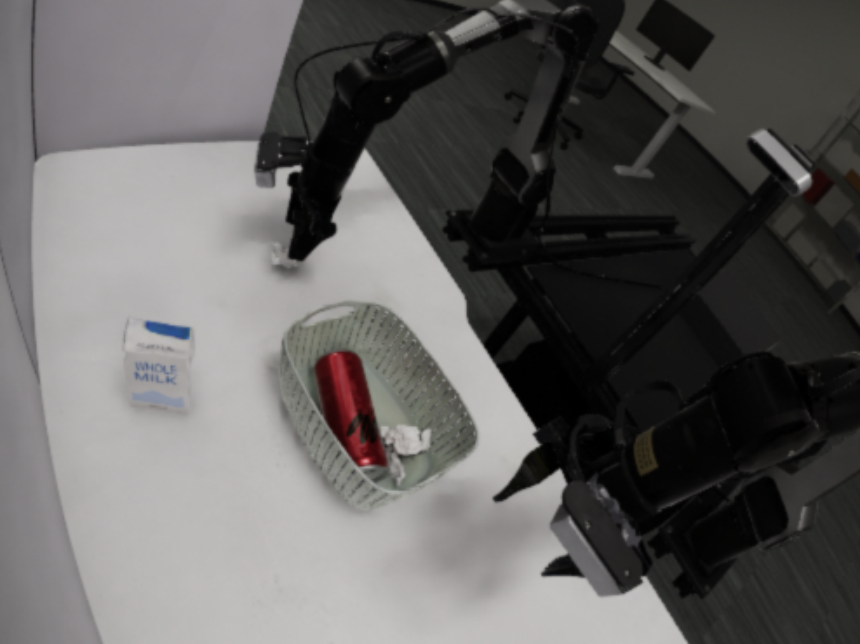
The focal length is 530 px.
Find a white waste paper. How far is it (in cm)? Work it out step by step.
Pixel: (415, 442)
Endpoints: (384, 440), (429, 440)
Size in pixels = 429 − 384 = 45 px
Real size ≈ 4.8 cm
Distance from the camera = focal length × real size ÷ size in pixels = 530 × 4.8 ÷ 45 = 56.5 cm
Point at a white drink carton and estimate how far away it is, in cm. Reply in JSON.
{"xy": [159, 380], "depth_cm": 45.0}
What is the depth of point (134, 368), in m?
0.430
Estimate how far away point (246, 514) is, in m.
0.468
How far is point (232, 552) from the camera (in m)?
0.437
